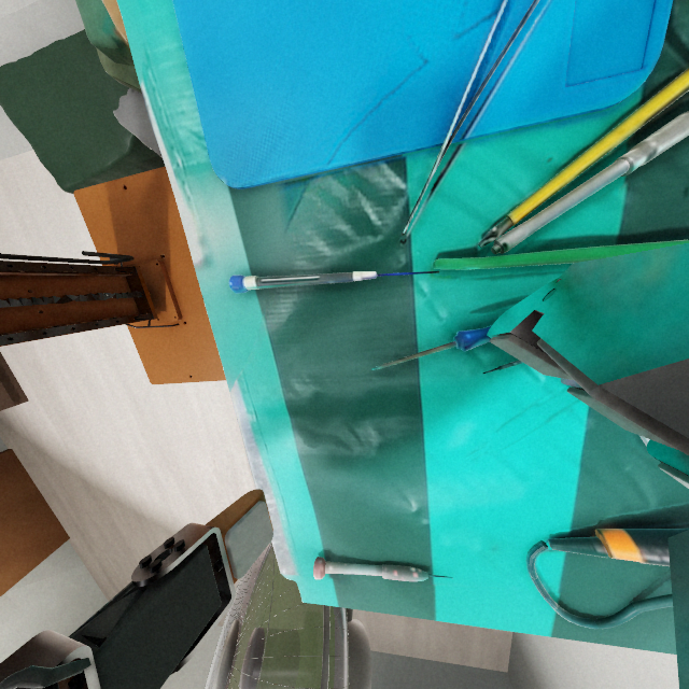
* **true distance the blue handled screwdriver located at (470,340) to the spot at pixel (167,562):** 165 mm.
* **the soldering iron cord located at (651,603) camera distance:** 147 mm.
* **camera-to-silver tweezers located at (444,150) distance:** 92 mm.
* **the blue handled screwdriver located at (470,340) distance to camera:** 111 mm.
